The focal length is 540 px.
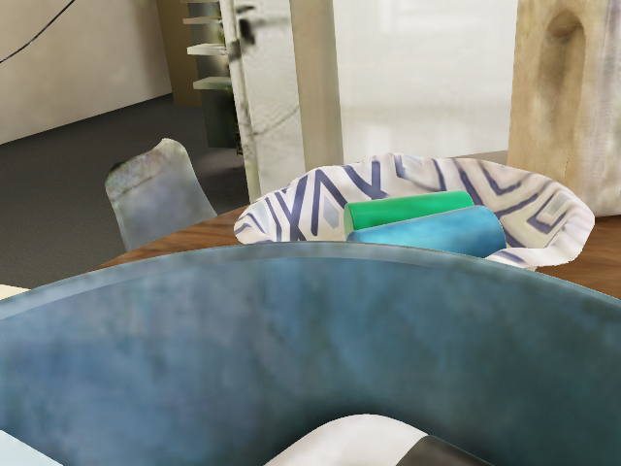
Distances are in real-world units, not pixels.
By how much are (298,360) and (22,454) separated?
0.07 metres

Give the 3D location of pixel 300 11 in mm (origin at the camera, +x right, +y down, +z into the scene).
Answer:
(-31, -671, 1644)

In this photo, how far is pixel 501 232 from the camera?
0.724ft

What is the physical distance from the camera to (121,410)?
5.14 inches

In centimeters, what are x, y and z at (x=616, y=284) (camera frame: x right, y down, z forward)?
(13.2, 2.2, 23.5)

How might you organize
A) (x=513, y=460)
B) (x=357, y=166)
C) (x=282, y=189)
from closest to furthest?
(x=513, y=460), (x=282, y=189), (x=357, y=166)

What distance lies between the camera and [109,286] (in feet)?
0.43

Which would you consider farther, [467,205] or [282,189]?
[282,189]

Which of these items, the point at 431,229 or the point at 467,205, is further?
the point at 467,205

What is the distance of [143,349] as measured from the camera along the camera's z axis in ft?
0.44

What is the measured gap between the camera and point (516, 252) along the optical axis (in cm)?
18.8

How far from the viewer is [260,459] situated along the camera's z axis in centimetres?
13.8

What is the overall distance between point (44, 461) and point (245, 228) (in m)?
0.15

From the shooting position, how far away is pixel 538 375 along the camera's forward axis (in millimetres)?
113

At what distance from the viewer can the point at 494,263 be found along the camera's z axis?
0.393 ft

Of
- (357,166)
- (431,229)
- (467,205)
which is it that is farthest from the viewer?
(357,166)

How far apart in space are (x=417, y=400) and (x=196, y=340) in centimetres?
5.6

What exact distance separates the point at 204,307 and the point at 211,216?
1.72 metres

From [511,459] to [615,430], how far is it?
0.92 inches

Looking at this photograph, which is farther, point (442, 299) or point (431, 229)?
point (431, 229)

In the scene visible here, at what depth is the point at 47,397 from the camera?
123 mm

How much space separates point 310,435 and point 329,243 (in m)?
0.04

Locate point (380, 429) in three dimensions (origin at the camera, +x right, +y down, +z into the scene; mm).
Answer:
(15, 42, 116)
